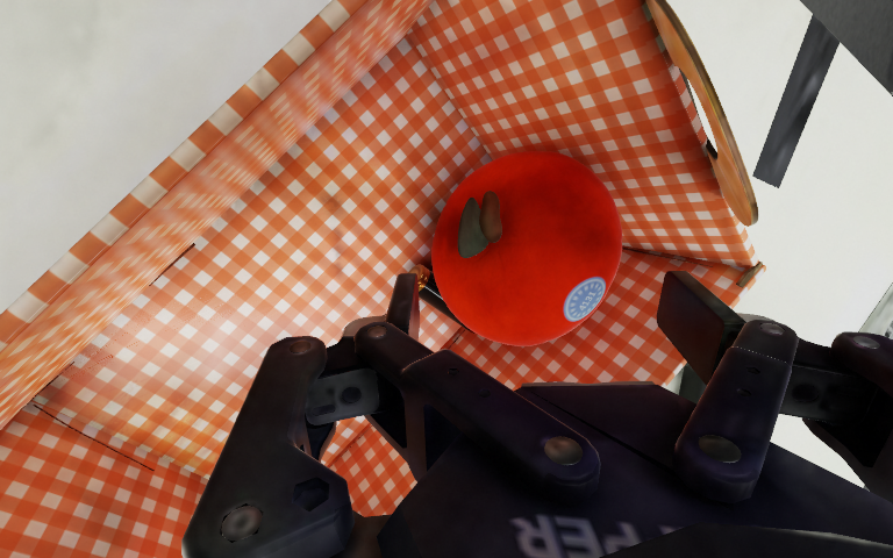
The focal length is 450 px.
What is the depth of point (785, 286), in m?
0.39
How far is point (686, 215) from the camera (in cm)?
18.4
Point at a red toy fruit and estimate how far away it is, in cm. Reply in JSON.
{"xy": [528, 220], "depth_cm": 17.0}
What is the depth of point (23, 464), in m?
0.15
